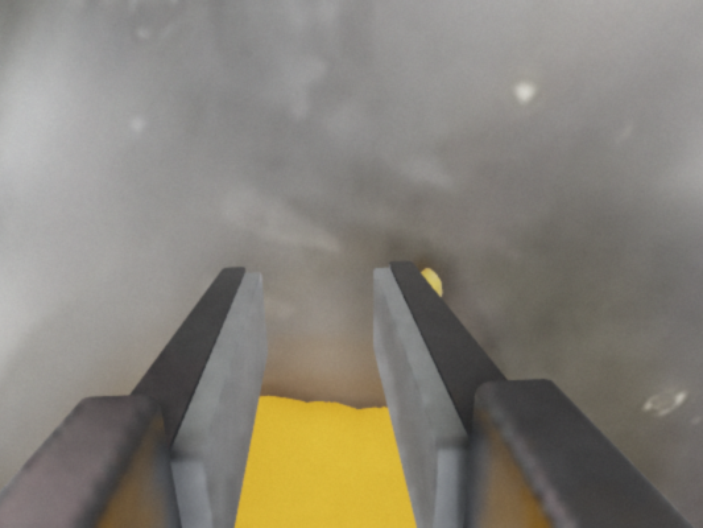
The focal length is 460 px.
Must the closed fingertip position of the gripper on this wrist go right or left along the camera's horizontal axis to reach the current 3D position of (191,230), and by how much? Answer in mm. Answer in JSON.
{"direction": "left", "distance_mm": 37}

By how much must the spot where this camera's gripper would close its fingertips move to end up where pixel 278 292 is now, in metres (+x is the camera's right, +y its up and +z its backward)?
(-0.014, 0.001, -0.040)

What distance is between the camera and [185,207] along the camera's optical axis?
120 mm

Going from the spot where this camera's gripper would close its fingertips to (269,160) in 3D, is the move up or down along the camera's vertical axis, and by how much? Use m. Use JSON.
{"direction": "up", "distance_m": 0.036}

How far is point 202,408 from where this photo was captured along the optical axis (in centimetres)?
4.6

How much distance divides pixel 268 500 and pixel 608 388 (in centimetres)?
10.6

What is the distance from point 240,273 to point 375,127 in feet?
0.184

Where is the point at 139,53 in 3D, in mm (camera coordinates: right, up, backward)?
(-51, 50, -107)

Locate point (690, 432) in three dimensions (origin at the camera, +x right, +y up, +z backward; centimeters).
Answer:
(10.7, -5.3, -15.3)

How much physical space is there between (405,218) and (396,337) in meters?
0.066

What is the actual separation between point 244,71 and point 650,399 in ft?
0.500

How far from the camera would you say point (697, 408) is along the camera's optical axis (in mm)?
150

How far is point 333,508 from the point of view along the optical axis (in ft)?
0.388

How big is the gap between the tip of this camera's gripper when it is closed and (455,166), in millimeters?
57

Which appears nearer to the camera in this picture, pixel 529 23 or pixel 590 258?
pixel 529 23

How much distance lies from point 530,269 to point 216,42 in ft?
0.332

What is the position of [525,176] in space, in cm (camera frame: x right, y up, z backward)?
(4.5, 2.3, -12.3)

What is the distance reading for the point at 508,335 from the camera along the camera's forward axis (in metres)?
0.138

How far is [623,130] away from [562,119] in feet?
0.052

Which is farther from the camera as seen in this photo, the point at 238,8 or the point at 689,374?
the point at 689,374

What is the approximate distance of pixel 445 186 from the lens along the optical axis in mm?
122

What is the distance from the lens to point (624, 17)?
112 mm

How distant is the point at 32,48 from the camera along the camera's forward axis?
10.6cm

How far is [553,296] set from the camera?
0.135 metres
